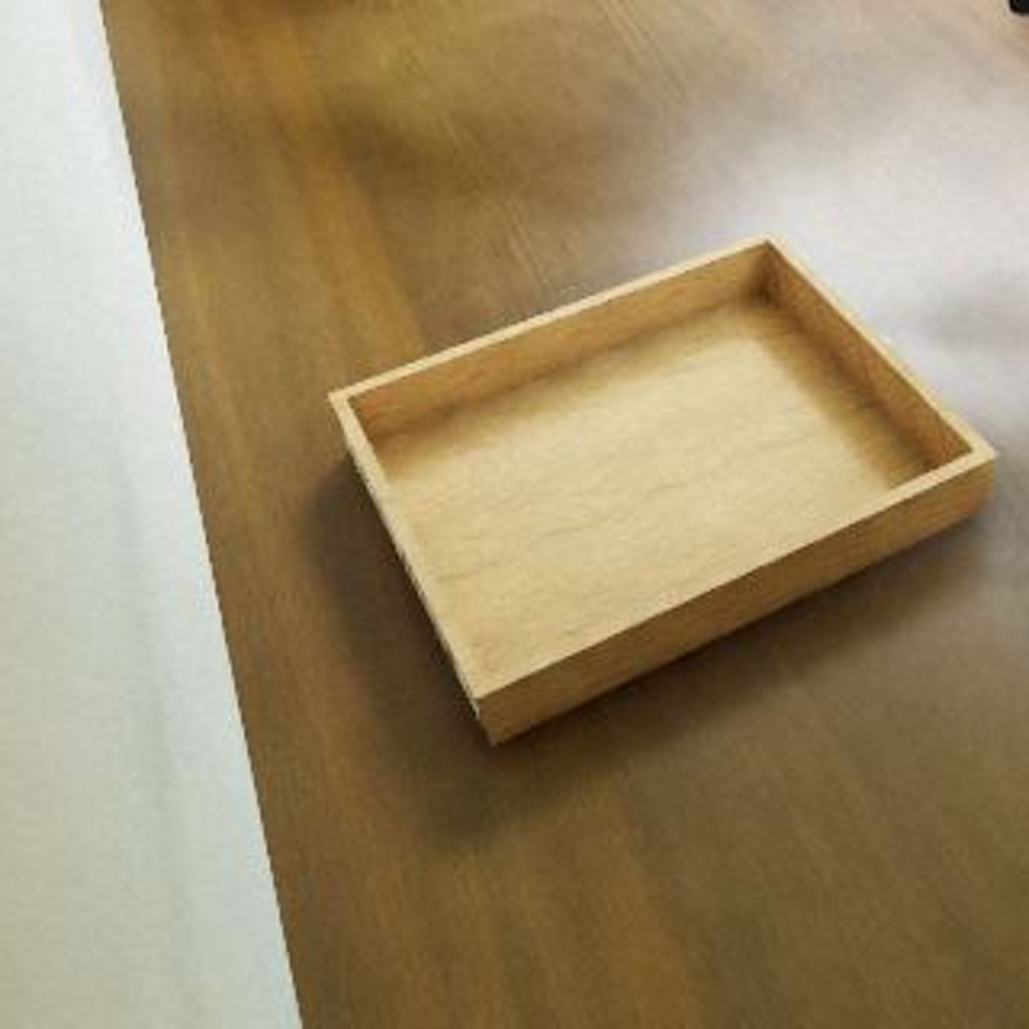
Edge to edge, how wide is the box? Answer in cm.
28.8
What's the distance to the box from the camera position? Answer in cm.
58.1
